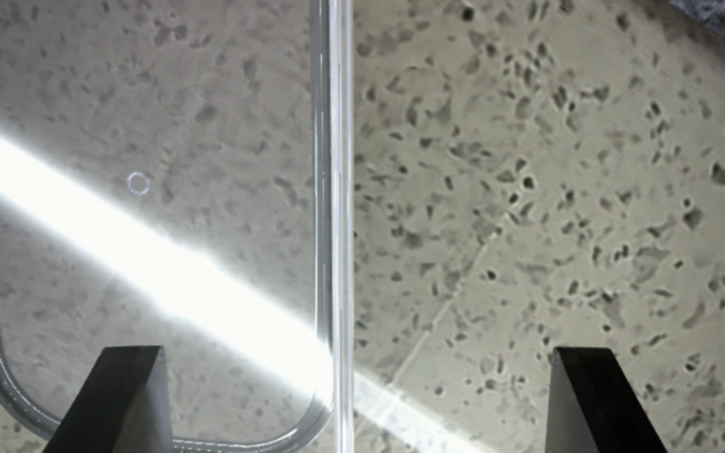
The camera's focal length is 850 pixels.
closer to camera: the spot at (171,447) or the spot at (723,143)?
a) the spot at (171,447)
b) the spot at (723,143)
a) the spot at (171,447)
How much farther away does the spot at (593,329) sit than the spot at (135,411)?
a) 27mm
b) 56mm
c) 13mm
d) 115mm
d) 115mm
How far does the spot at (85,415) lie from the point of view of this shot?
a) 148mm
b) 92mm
b) 92mm
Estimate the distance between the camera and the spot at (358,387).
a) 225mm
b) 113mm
a) 225mm
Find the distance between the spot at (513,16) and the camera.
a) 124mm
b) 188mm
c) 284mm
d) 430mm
b) 188mm
